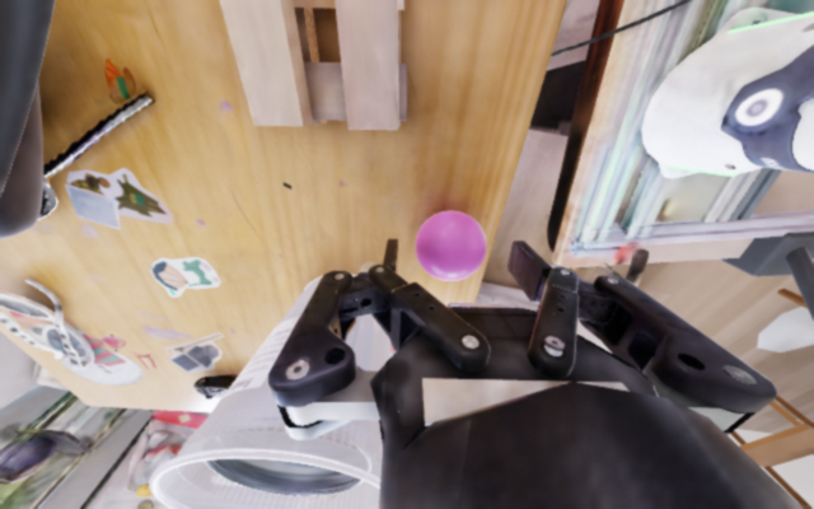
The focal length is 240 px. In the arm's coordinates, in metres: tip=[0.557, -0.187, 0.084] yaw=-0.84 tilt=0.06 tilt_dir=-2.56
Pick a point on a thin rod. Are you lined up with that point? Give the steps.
Thin rod: pixel (84, 139)
Going straight down, the gripper lands at: (447, 230)
Gap right in the picture: about -0.237 m
Gap up in the picture: about 0.062 m
Picture right, in the arm's axes = (cos(yaw), sin(yaw)) = (cos(-0.84), sin(-0.84)) = (0.667, -0.745)
Picture up, in the arm's axes = (-sin(yaw), cos(yaw)) = (0.745, 0.667)
Move = gap right * picture right + gap up * picture up = -0.237 * (0.667, -0.745) + 0.062 * (0.745, 0.667) = (-0.112, 0.218) m
Target = tip + move = (0.557, -0.187) + (-0.112, 0.218) = (0.445, 0.031) m
Length of the move = sqrt((-0.112)^2 + 0.218^2) = 0.245 m
Lined up (within 0.02 m)? 0.245 >= 0.02, so no
